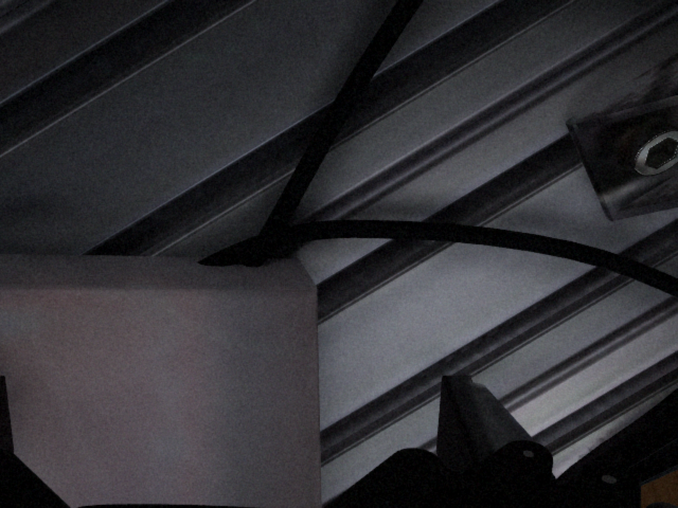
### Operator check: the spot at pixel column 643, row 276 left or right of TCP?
Right

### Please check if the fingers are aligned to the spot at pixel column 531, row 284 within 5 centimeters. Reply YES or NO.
NO

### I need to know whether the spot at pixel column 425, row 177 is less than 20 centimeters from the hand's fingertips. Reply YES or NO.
YES

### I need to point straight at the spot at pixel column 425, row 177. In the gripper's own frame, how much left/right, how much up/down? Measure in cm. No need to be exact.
5 centimeters to the right; 4 centimeters up

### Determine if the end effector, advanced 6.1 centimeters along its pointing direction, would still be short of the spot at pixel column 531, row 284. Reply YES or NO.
NO

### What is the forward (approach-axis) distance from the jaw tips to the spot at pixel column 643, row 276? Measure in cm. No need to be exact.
Approx. 3 centimeters

